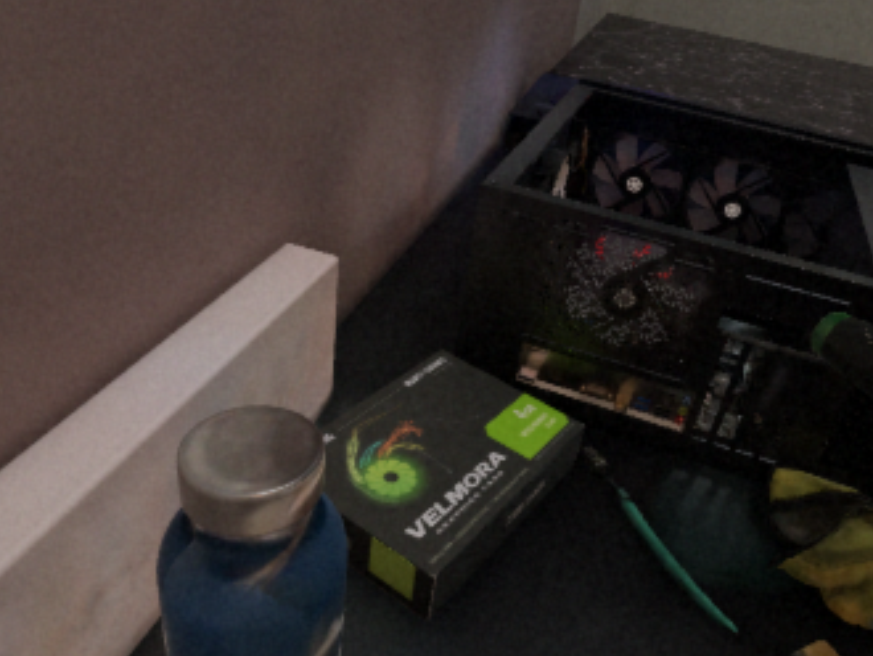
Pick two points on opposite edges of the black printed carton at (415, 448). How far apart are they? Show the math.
Real span: about 16.0 cm
Edge pixels: (363, 399), (508, 534)
Span in pixels = sqrt((508 - 363)^2 + (534 - 399)^2) = 198 px
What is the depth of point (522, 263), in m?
0.650
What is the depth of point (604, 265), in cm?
62.8
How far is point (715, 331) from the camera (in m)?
0.626
